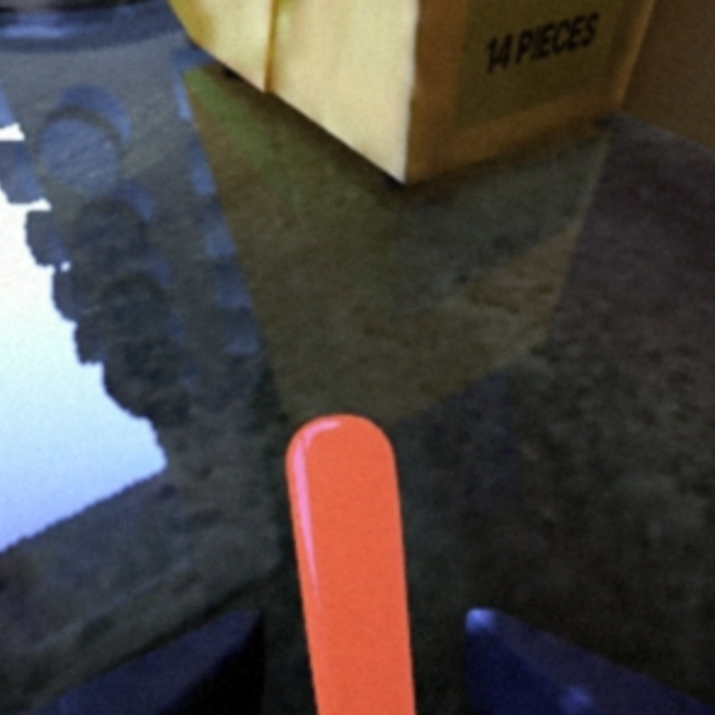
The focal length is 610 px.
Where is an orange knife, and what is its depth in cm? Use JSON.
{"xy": [328, 500], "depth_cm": 11.8}
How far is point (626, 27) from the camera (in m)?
0.206
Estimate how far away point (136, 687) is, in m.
0.055
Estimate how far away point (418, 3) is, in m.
0.158
